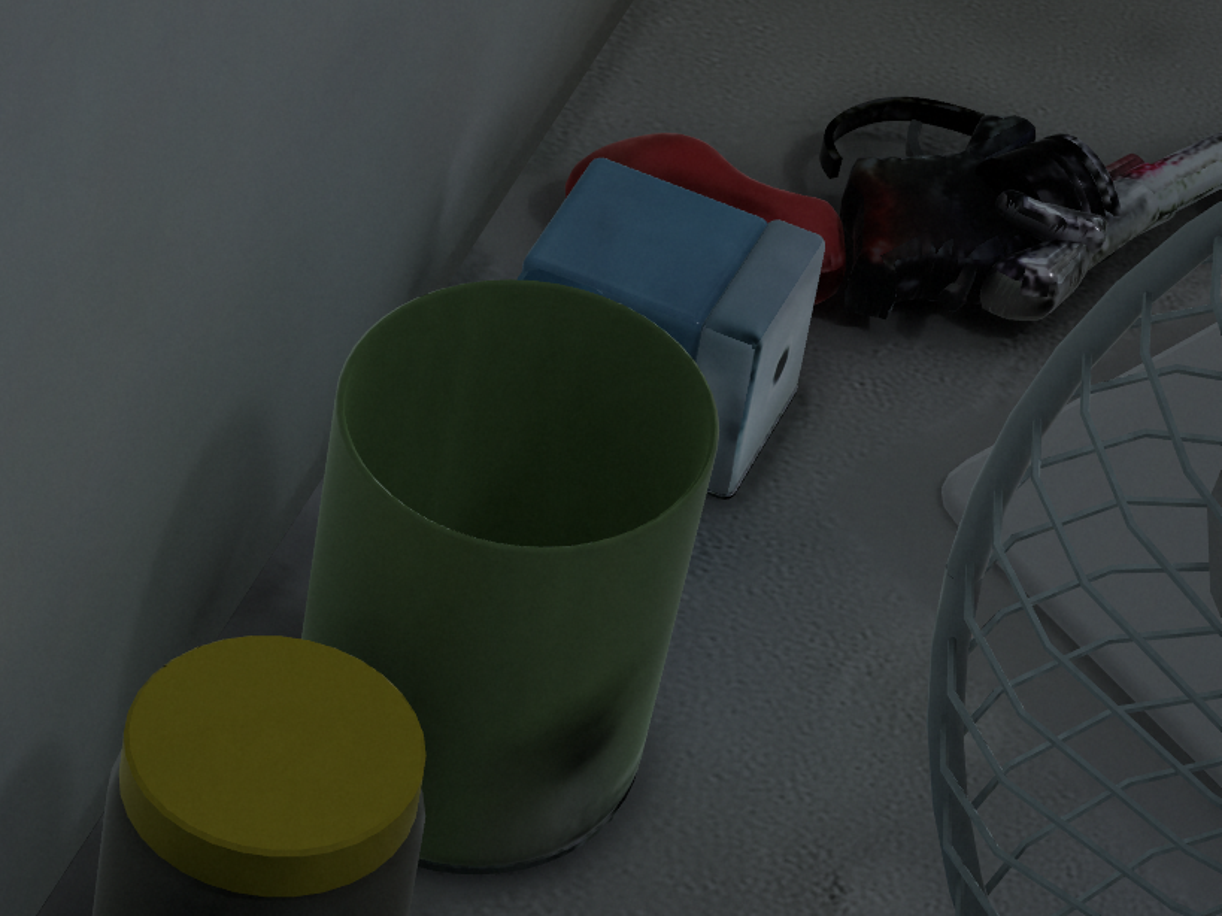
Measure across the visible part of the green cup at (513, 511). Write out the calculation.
True span ≈ 13.0 cm
Endpoints: (461, 874), (546, 282)
Apparent span = sqrt((546 - 461)^2 + (874 - 282)^2) = 598 px
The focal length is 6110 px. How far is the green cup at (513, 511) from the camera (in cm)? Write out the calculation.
Distance from the camera = focal length * true span / apparent span = 6110 * 13.0 / 598 = 132.8 cm
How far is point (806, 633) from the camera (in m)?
1.396
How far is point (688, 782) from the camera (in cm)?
135.8
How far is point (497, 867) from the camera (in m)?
1.328
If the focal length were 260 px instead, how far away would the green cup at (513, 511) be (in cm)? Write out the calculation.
Distance from the camera = focal length * true span / apparent span = 260 * 13.0 / 598 = 5.7 cm
